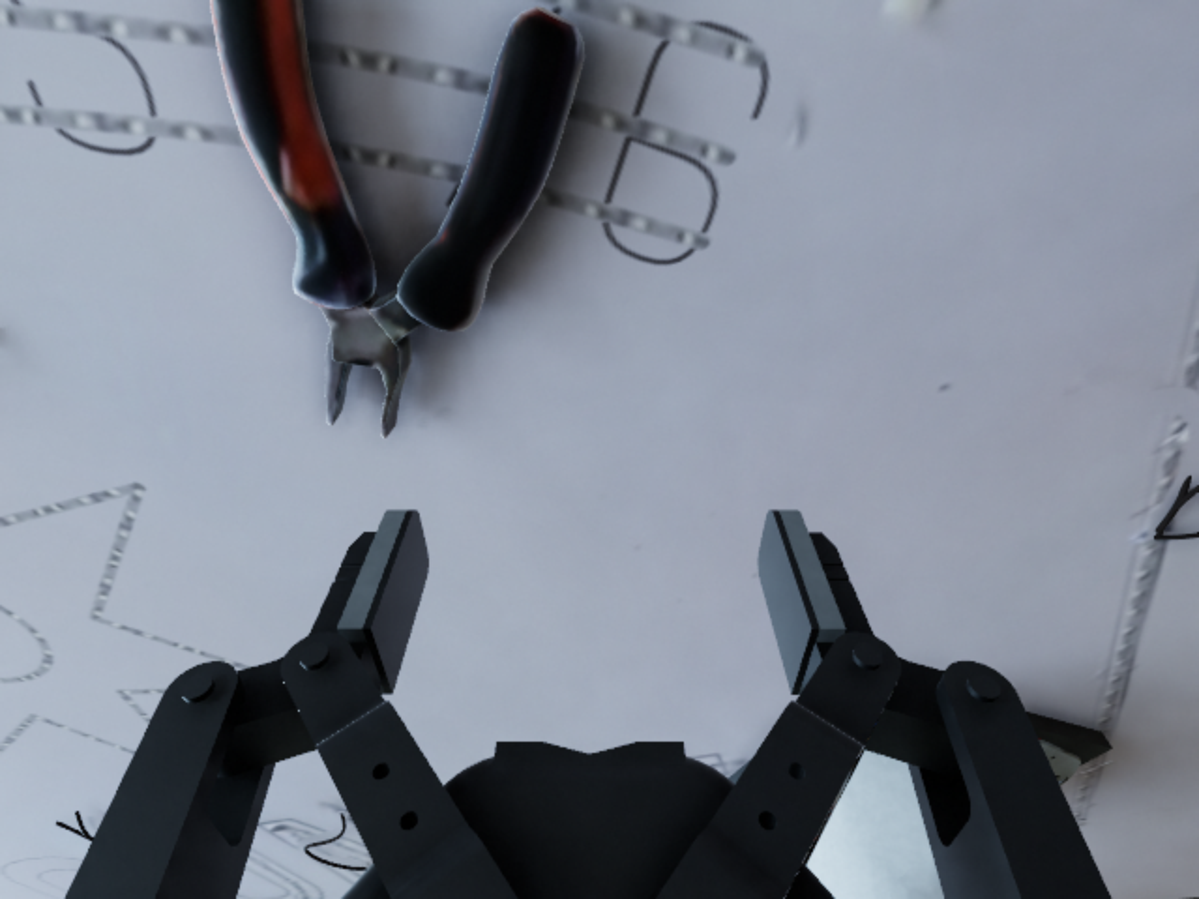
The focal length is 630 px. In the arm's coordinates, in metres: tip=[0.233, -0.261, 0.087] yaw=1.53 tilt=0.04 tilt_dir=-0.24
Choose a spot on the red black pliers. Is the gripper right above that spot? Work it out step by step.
Red black pliers: at (300, 169)
Going straight down, the gripper lands at: (597, 323)
Offset right in the picture ≈ -0.093 m
Offset up in the picture ≈ 0.062 m
Picture right, in the arm's axes = (cos(yaw), sin(yaw)) = (cos(1.53), sin(1.53)) = (0.041, 0.999)
Picture up, in the arm's axes = (-sin(yaw), cos(yaw)) = (-0.999, 0.041)
Move = offset right · picture right + offset up · picture up = -0.093 · (0.041, 0.999) + 0.062 · (-0.999, 0.041) = (-0.066, -0.090) m
New position = tip + move = (0.233, -0.261) + (-0.066, -0.090) = (0.167, -0.351) m
Length of the move = √((-0.066)² + (-0.090)²) = 0.112 m
Lined up (within 0.02 m)? 0.112 ≥ 0.02, so no
